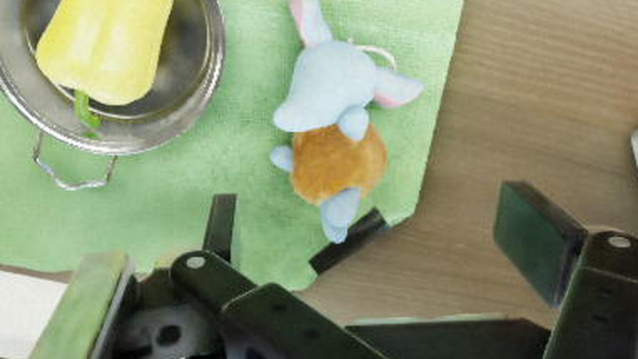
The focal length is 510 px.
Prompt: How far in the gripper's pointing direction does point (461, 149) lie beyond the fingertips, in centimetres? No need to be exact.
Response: Roughly 10 cm

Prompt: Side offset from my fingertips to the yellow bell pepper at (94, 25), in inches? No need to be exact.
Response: 4 in left

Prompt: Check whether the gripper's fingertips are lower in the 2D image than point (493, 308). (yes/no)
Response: No

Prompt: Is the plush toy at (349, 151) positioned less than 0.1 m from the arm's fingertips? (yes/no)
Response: Yes

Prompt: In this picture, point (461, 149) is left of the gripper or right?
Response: Right

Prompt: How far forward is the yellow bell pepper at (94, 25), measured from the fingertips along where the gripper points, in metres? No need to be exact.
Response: Roughly 0.05 m

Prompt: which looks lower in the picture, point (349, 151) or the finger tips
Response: The finger tips

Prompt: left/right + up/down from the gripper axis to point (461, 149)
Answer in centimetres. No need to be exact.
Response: 7 cm right; 2 cm down

